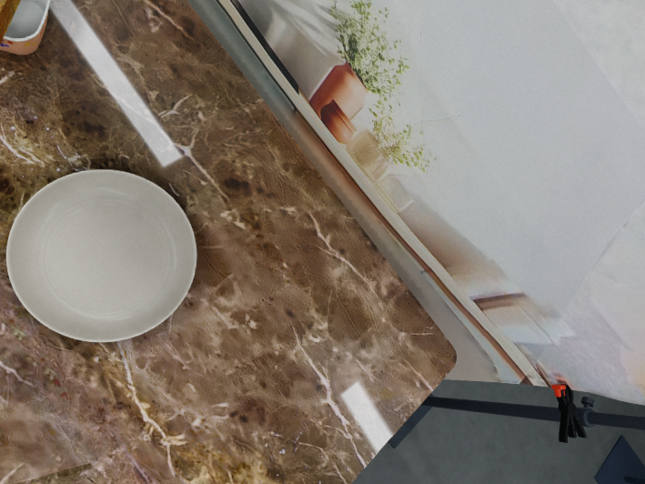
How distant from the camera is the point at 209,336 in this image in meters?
0.802

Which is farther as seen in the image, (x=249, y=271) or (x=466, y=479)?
(x=466, y=479)

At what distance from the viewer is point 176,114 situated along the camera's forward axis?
86.1 cm

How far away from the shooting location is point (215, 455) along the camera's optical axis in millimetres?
766

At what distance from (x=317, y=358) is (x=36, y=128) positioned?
559mm

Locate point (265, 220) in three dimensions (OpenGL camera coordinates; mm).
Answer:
(-97, 36, -878)

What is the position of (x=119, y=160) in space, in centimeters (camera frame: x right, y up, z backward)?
(-31.7, 12.6, -81.0)

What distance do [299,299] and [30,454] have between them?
437 millimetres

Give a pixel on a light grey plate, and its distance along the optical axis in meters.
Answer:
(81, 275), 0.747 meters

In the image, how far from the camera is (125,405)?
29.00 inches

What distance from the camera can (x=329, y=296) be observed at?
2.926ft

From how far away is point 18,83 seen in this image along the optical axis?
78.0 centimetres

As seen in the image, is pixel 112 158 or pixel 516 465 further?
pixel 516 465

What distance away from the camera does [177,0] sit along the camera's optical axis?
90.9 centimetres

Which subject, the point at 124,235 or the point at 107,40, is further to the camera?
the point at 107,40

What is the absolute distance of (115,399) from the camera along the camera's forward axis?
0.733m

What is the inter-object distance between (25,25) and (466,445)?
1693 millimetres

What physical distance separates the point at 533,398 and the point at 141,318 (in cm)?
161.8
